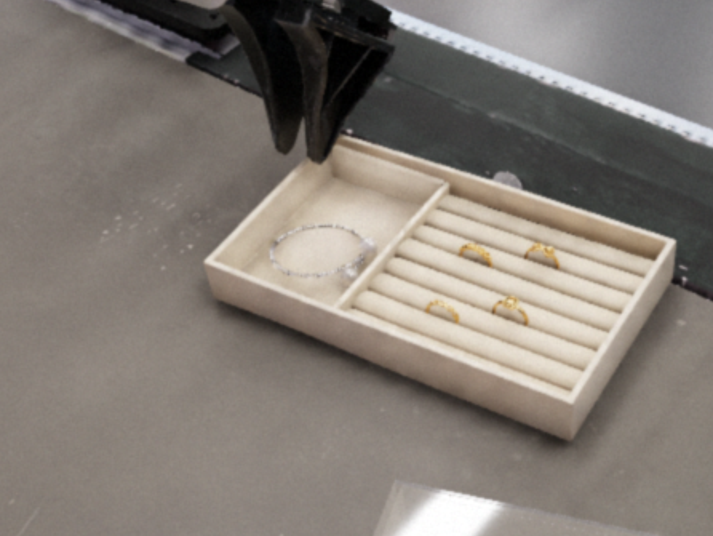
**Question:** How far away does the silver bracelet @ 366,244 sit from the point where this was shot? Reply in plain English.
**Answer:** From the viewpoint of this photo, the silver bracelet @ 366,244 is 0.752m away.

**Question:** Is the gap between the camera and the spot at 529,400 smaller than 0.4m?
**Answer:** nope

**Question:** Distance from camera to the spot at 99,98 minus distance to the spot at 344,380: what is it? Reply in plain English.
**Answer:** Along the optical axis, the spot at 99,98 is offset behind the spot at 344,380 by 0.212m.

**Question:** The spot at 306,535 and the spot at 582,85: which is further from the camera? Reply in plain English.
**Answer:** Of the pair the spot at 306,535 and the spot at 582,85, the one farther out is the spot at 582,85.

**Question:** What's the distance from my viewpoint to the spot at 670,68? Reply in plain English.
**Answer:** Measured from the camera, the spot at 670,68 is 0.880m away.

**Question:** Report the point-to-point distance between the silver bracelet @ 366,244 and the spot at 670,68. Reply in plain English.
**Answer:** The estimated distance from the spot at 670,68 to the silver bracelet @ 366,244 is 0.271m.

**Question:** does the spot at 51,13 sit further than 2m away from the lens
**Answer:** nope

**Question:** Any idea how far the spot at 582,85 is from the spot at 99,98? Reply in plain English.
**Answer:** Straight-line distance, the spot at 582,85 to the spot at 99,98: 0.330m.

